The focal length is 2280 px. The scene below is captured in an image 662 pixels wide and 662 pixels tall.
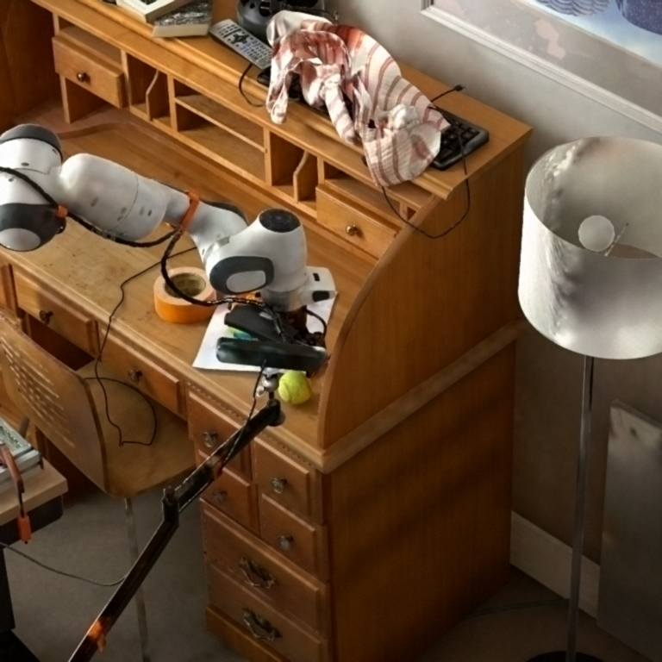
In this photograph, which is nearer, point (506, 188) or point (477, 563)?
point (506, 188)

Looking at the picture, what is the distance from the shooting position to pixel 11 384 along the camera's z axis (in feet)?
15.02

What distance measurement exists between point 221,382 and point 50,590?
2.805ft

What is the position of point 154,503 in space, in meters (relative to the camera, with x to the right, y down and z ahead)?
(-0.388, 0.380, 5.007)

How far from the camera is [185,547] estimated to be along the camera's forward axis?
192.90 inches

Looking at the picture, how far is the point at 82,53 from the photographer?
4640 millimetres

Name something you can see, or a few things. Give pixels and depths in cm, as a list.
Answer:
- remote control (246,49): 424.1 cm
- yellow-green tennis ball (289,387): 411.1 cm
- floor lamp (609,296): 366.6 cm
- small desk drawer (93,72): 463.0 cm
- book (191,17): 432.9 cm
- red striped cloth (382,100): 403.6 cm

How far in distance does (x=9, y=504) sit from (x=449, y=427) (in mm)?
871

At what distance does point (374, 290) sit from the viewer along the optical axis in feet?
12.92

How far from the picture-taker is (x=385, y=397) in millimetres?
4121

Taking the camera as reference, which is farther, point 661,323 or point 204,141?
point 204,141

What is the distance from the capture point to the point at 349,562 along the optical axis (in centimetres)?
427.6

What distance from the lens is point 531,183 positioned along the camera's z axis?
12.476ft

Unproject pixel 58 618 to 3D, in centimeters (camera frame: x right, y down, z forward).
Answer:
(-56.9, 60.0, 475.1)

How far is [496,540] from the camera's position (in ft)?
15.31

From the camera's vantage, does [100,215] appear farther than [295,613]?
No

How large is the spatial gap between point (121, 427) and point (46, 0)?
87.5 cm

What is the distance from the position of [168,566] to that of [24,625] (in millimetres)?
333
